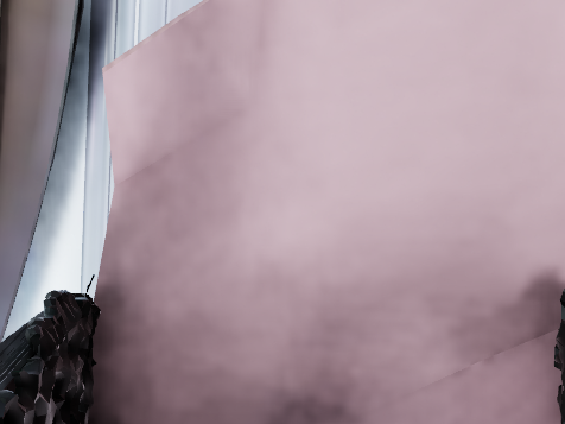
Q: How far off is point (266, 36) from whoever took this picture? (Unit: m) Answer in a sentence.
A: Along the camera's viewing axis, point (266, 36) is 0.087 m out.
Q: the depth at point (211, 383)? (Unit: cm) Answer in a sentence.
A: The camera sees point (211, 383) at a depth of 9.6 cm.
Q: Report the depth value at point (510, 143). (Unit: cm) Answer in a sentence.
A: Seen from the camera, point (510, 143) lies at a depth of 8.4 cm.
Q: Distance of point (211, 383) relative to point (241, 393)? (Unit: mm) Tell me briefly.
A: Straight-line distance, point (241, 393) to point (211, 383): 4 mm.
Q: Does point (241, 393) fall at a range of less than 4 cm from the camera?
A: no
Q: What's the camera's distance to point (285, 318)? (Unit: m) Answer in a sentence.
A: The camera sees point (285, 318) at a depth of 0.095 m.
